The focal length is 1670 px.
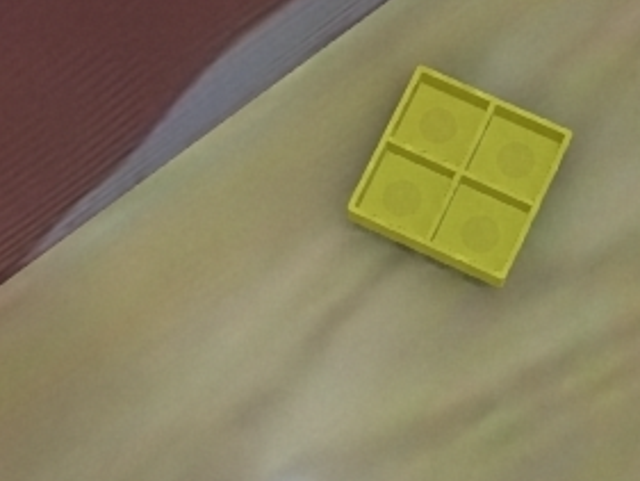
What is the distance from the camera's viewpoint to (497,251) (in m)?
0.31

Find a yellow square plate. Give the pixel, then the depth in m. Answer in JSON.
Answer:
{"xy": [431, 153], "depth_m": 0.312}

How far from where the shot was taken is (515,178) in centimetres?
31.0

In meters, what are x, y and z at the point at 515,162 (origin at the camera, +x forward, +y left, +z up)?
(0.311, -0.037, 0.014)

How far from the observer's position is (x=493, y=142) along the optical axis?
1.024 ft

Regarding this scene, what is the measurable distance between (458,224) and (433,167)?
12mm

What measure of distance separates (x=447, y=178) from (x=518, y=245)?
2.0 cm

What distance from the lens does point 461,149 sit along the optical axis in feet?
1.02

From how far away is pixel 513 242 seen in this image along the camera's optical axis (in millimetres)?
306

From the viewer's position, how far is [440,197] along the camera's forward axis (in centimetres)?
30.9

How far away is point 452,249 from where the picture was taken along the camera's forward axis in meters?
0.31

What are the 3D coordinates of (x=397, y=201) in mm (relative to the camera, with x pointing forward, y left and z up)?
(309, -14, 7)

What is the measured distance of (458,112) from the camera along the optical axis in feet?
1.03
